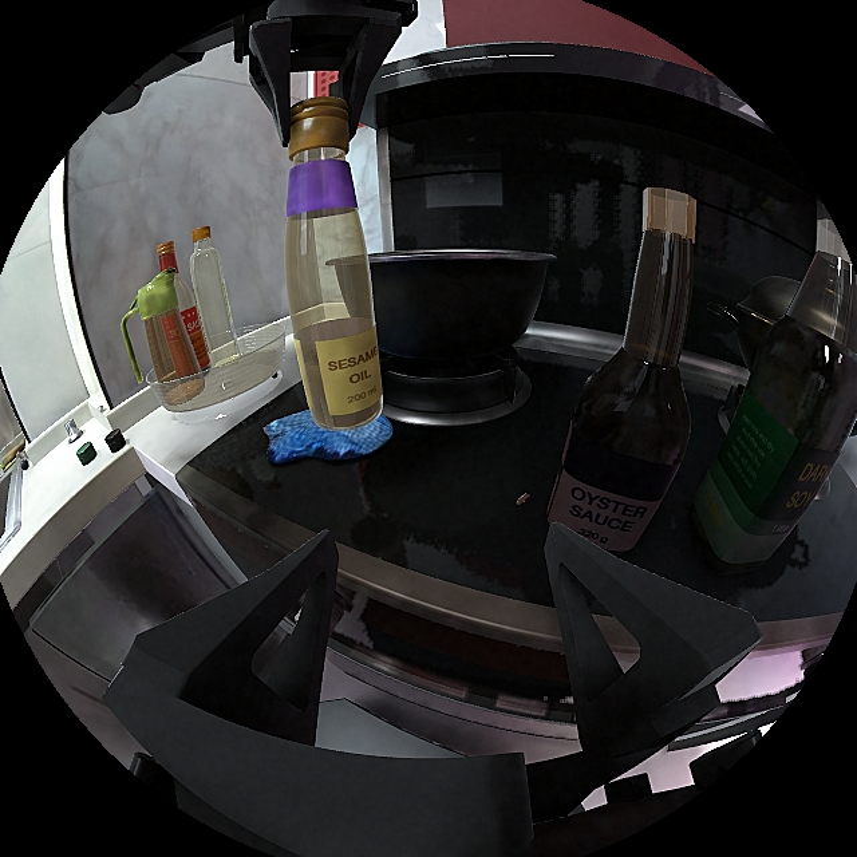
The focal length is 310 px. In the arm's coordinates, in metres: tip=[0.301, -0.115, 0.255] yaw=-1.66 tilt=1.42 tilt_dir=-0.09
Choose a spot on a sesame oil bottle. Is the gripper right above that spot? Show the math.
Sesame oil bottle: at (322, 295)
Going straight down, the gripper lands at: (442, 691)
Gap right in the picture ≈ -0.056 m
Gap up in the picture ≈ 0.091 m
Picture right, in the arm's axes = (cos(yaw), sin(yaw)) = (cos(-1.66), sin(-1.66)) = (-0.089, -0.996)
Picture up, in the arm's axes = (-sin(yaw), cos(yaw)) = (0.996, -0.089)
Move = gap right · picture right + gap up · picture up = -0.056 · (-0.089, -0.996) + 0.091 · (0.996, -0.089) = (0.096, 0.048) m
New position = tip + move = (0.301, -0.115) + (0.096, 0.048) = (0.397, -0.067) m
Distance to move = √(0.096² + 0.048²) = 0.107 m
Lined up (within 0.02 m)? 0.107 ≥ 0.02, so no
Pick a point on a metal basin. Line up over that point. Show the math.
Metal basin: at (468, 320)
Going straight down, the gripper lands at: (442, 691)
Gap right in the picture ≈ 0.030 m
Gap up in the picture ≈ 0.200 m
Picture right, in the arm's axes = (cos(yaw), sin(yaw)) = (cos(-1.66), sin(-1.66)) = (-0.089, -0.996)
Picture up, in the arm's axes = (-sin(yaw), cos(yaw)) = (0.996, -0.089)
Move = gap right · picture right + gap up · picture up = 0.030 · (-0.089, -0.996) + 0.200 · (0.996, -0.089) = (0.197, -0.048) m
New position = tip + move = (0.301, -0.115) + (0.197, -0.048) = (0.498, -0.163) m
Distance to move = √(0.197² + (-0.048)²) = 0.203 m
Lined up already (within 0.02 m)? 0.203 ≥ 0.02, so no
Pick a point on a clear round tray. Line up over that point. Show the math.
Clear round tray: at (188, 394)
Going straight down, the gripper lands at: (442, 691)
Gap right in the picture ≈ -0.302 m
Gap up in the picture ≈ 0.213 m
Picture right, in the arm's axes = (cos(yaw), sin(yaw)) = (cos(-1.66), sin(-1.66)) = (-0.089, -0.996)
Picture up, in the arm's axes = (-sin(yaw), cos(yaw)) = (0.996, -0.089)
Move = gap right · picture right + gap up · picture up = -0.302 · (-0.089, -0.996) + 0.213 · (0.996, -0.089) = (0.239, 0.282) m
New position = tip + move = (0.301, -0.115) + (0.239, 0.282) = (0.540, 0.167) m
Distance to move = √(0.239² + 0.282²) = 0.370 m
Lined up already (within 0.02 m)? 0.370 ≥ 0.02, so no
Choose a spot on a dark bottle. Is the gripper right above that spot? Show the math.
Dark bottle: at (741, 485)
Going straight down, the gripper lands at: (442, 691)
Gap right in the picture ≈ 0.185 m
Gap up in the picture ≈ 0.017 m
Picture right, in the arm's axes = (cos(yaw), sin(yaw)) = (cos(-1.66), sin(-1.66)) = (-0.089, -0.996)
Picture up, in the arm's axes = (-sin(yaw), cos(yaw)) = (0.996, -0.089)
Move = gap right · picture right + gap up · picture up = 0.185 · (-0.089, -0.996) + 0.017 · (0.996, -0.089) = (0.000, -0.186) m
New position = tip + move = (0.301, -0.115) + (0.000, -0.186) = (0.301, -0.301) m
Distance to move = √(0.000² + (-0.186)²) = 0.186 m
Lined up (within 0.02 m)? 0.186 ≥ 0.02, so no
